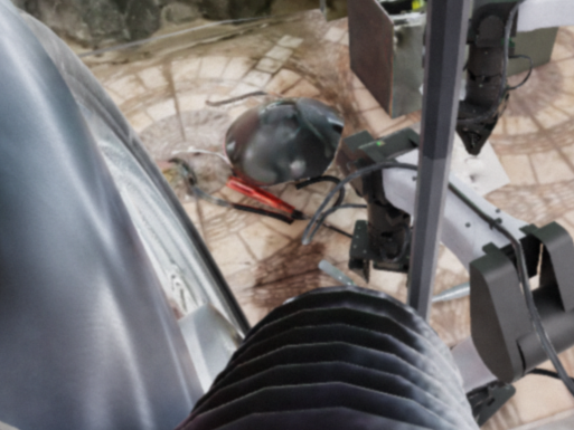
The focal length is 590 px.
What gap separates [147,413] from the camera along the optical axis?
0.161 metres

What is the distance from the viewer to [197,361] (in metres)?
0.479

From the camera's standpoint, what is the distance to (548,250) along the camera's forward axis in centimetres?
48.9

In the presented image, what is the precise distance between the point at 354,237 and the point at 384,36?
54.3 cm

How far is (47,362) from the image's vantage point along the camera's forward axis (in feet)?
0.454

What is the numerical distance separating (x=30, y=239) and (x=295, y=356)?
0.300ft

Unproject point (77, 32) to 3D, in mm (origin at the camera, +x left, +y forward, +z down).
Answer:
(520, 1498, -454)

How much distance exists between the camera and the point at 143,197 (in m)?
0.703

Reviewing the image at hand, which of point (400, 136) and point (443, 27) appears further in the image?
point (400, 136)

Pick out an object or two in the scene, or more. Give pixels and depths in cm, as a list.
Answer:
- black headlight (285, 135): 110.9 cm
- red handled screwdriver (262, 197): 116.3 cm

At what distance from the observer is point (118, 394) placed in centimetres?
15.3

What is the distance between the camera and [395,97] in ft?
4.110

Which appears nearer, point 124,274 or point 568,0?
point 124,274

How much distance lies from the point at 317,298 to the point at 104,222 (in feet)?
0.287

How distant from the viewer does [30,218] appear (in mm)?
158

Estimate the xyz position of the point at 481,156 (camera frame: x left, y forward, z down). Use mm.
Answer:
(-401, 1189, -120)

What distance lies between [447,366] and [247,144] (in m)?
1.067

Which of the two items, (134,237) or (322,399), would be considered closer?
(322,399)
